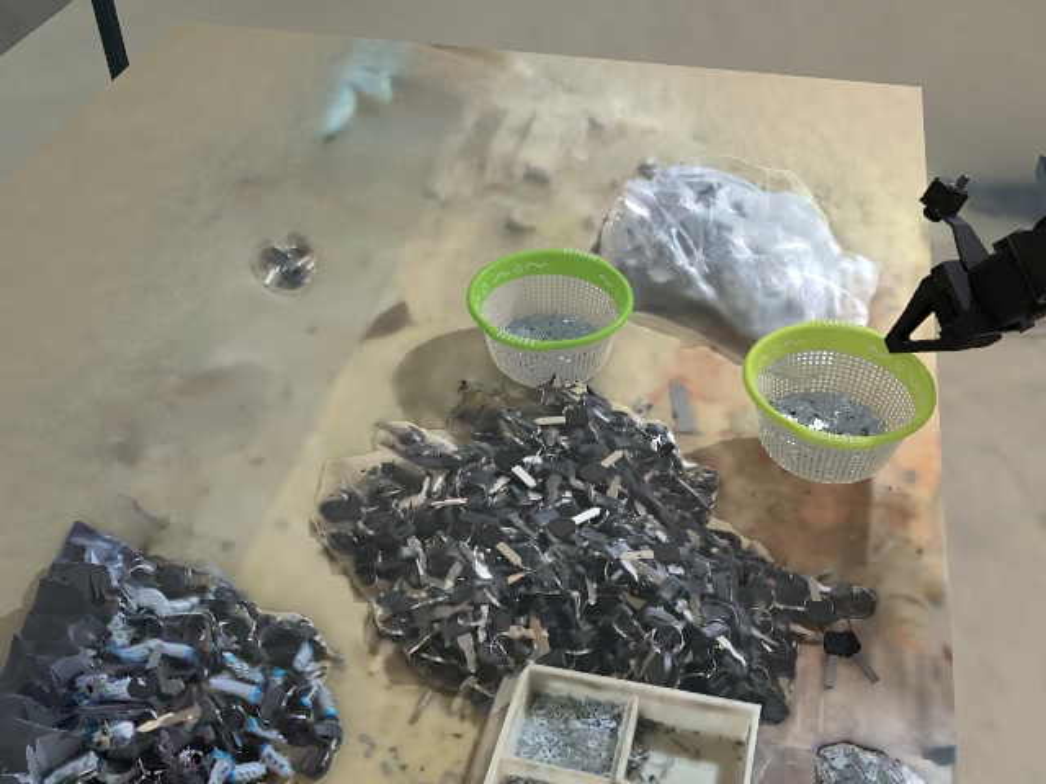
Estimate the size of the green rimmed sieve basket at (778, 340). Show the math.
Physical size ≈ 15.0 cm
Edge pixels: (766, 335), (894, 453)
Size in the image = sqrt((894 - 766)^2 + (453 - 335)^2) = 174 px
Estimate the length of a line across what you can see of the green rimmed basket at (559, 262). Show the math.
Physical size ≈ 14.6 cm
Edge pixels: (477, 324), (632, 308)
Size in the image = sqrt((632 - 477)^2 + (324 - 308)^2) = 156 px
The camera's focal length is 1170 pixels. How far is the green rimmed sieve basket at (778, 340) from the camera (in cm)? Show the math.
Distance from the camera = focal length * physical size / size in the image = 1170 * 15.0 / 174 = 100.9 cm
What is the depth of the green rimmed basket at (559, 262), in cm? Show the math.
Distance from the camera = focal length * physical size / size in the image = 1170 * 14.6 / 156 = 109.5 cm
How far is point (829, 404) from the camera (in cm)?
105.8
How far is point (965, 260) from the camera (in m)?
0.946
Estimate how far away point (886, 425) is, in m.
1.043
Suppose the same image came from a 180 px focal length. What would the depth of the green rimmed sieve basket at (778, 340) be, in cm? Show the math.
Distance from the camera = focal length * physical size / size in the image = 180 * 15.0 / 174 = 15.5 cm
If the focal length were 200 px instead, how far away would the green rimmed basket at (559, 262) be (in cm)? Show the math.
Distance from the camera = focal length * physical size / size in the image = 200 * 14.6 / 156 = 18.7 cm
